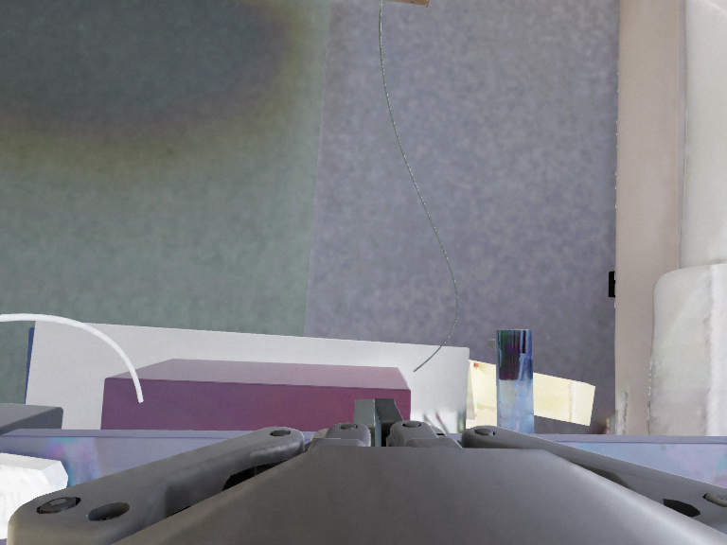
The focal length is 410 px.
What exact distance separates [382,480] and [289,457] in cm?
8.6

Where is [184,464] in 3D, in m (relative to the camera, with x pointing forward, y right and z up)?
(0.086, -0.037, -0.040)

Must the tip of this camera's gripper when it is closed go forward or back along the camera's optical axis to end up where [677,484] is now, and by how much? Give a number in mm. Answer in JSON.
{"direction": "back", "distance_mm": 80}

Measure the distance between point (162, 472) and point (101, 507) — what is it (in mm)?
14

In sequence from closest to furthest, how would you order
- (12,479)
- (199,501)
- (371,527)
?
(371,527) < (199,501) < (12,479)

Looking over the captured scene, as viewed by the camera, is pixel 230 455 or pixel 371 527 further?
pixel 230 455

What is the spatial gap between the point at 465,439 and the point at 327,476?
0.09m

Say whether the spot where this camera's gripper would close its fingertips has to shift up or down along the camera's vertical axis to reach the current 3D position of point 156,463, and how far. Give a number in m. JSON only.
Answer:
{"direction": "up", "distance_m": 0.018}

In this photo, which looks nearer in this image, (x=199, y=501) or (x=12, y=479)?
(x=199, y=501)

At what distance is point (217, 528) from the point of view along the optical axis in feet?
0.08

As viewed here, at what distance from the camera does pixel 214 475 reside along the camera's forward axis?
0.09 meters

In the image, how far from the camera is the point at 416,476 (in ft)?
0.08

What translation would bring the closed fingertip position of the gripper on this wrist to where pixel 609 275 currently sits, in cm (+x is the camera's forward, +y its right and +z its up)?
(79.1, 56.1, 5.1)

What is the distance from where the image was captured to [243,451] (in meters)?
0.09

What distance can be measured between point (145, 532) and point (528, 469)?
0.03m

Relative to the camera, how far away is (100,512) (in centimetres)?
6.8

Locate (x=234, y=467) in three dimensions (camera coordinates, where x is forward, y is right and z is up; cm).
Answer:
(9.1, -2.9, -4.3)

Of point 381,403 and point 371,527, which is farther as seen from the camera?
point 381,403

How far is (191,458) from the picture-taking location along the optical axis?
89 millimetres

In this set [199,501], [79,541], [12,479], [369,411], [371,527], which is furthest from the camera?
[12,479]

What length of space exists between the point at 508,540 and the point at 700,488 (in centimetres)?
8.2

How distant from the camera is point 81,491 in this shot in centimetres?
7.3

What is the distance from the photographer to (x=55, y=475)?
0.620ft

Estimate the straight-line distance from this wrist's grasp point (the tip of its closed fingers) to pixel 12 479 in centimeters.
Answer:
16.7

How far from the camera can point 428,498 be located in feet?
0.07

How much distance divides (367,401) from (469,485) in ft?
0.43

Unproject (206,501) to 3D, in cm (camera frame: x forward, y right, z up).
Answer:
(2.8, -1.1, -1.6)
